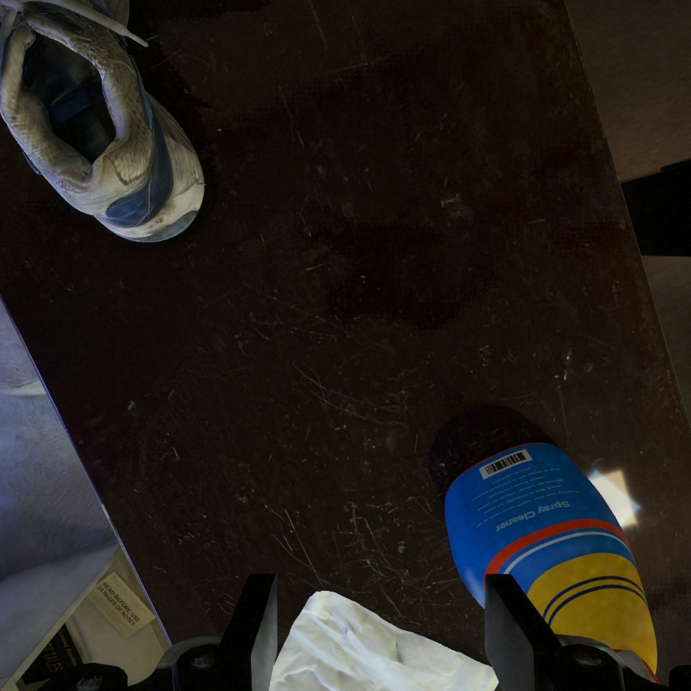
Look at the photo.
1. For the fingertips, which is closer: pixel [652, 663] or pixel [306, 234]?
Pixel [652, 663]
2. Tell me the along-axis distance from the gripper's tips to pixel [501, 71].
24.6 cm
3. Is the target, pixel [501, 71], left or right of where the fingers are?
Right
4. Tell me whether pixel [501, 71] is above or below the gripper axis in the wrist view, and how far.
Up 26.8 cm
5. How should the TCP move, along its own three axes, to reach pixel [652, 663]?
Right 13.4 cm, down 7.9 cm and forward 10.5 cm
